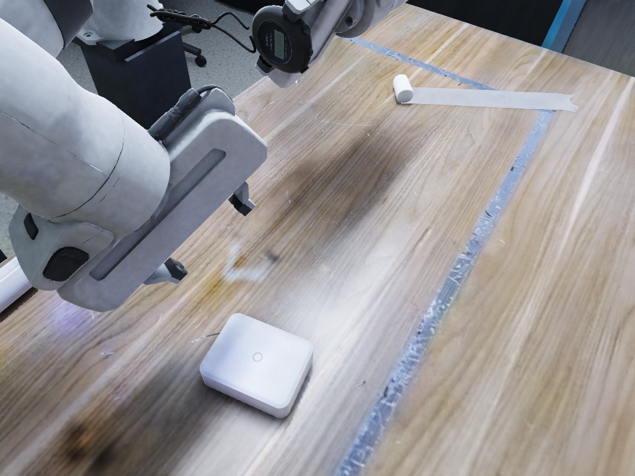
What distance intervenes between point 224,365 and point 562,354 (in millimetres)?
370

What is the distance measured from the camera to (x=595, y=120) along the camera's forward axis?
0.800m

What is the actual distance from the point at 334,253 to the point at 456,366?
198 mm

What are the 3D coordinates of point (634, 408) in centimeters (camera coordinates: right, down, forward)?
(32.9, 17.7, 48.2)

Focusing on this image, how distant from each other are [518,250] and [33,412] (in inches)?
23.04

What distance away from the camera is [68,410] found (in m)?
0.459

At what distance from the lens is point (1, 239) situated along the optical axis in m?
1.674

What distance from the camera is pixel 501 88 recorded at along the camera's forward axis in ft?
2.799

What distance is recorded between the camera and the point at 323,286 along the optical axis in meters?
0.563

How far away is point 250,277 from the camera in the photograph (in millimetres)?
567

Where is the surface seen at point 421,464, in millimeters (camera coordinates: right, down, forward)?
(98, 215, 440)

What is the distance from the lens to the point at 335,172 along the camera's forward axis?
69.2 centimetres

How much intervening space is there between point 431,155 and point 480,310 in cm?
27.8

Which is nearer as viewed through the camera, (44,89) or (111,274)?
(44,89)

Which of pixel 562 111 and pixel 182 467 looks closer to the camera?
pixel 182 467

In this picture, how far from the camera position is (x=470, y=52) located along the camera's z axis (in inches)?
36.61

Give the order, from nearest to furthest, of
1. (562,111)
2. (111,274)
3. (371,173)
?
1. (111,274)
2. (371,173)
3. (562,111)
